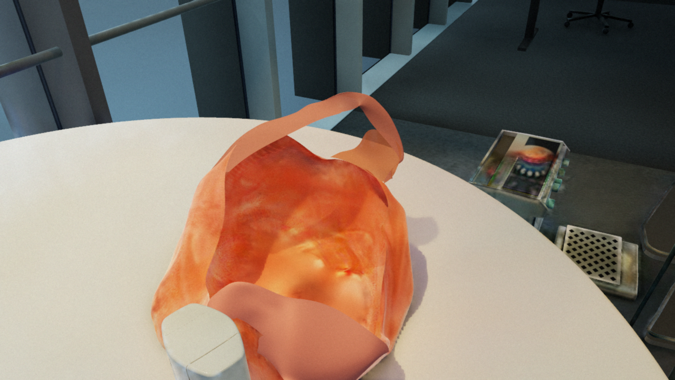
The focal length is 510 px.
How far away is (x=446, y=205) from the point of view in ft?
1.676

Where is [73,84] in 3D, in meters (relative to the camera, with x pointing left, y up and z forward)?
(0.795, 0.318, 1.526)

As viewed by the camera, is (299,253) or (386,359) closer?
(386,359)

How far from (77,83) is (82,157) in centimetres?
103.0

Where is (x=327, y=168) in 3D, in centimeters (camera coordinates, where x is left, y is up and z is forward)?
(0.9, 2.0, 47.8)

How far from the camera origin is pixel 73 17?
1.421 meters

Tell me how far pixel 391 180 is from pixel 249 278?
20.2 cm

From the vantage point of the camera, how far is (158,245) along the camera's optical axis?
18.71 inches

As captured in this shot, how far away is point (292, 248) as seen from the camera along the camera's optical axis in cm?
46.1

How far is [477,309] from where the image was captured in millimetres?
390

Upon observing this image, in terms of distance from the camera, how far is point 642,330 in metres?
1.734

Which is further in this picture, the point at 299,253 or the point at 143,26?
the point at 143,26

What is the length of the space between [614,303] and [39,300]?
191.8cm

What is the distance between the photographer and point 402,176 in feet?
1.844

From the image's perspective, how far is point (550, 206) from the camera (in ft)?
5.948

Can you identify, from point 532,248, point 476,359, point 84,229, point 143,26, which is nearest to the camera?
point 476,359

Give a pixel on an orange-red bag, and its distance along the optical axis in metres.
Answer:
(289,255), 0.453 metres

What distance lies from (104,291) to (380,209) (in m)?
0.244
